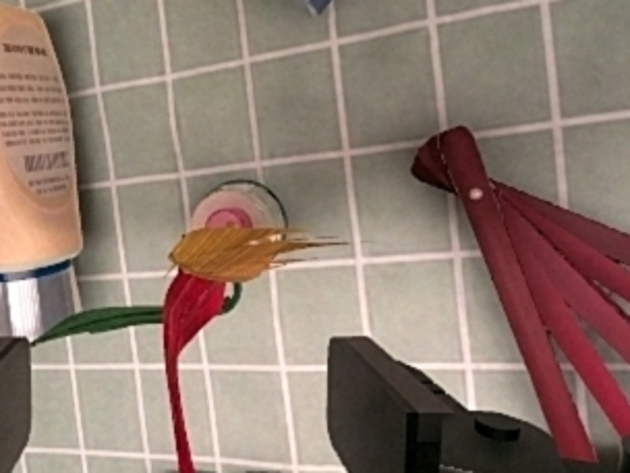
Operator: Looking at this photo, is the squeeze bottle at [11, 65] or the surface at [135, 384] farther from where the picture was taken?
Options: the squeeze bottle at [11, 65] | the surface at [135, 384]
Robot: the surface at [135, 384]
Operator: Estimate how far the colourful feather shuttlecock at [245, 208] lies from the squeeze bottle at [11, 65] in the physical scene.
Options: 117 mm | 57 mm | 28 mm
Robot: 117 mm
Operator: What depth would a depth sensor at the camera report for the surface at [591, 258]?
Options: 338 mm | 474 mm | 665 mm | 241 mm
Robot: 241 mm
